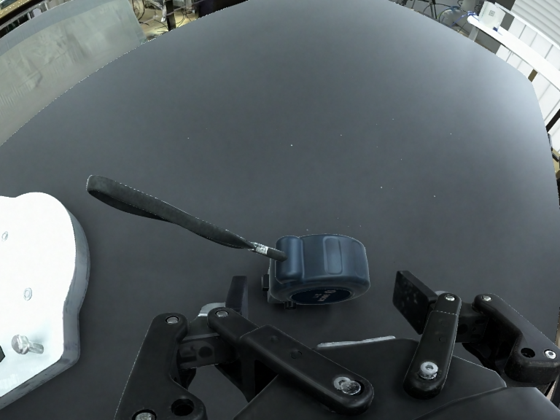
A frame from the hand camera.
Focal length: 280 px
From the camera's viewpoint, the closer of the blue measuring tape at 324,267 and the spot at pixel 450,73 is the blue measuring tape at 324,267.
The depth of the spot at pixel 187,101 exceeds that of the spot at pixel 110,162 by 5.3 cm.
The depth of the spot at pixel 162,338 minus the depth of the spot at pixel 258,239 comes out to -13.1 cm.
